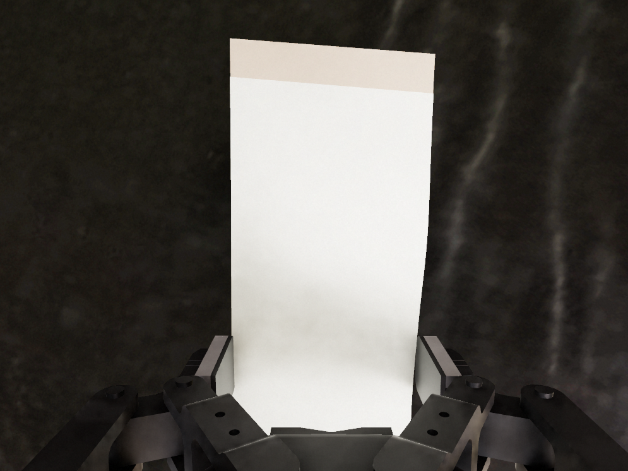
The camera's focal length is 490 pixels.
The camera sees the bookmark seen at x=336, y=203 at a depth of 0.179 m.
Measured from the camera, pixel x=35, y=299 is 0.246 m away.
Comparing pixel x=625, y=123 with pixel x=346, y=338, the nearer to the camera is pixel x=346, y=338.
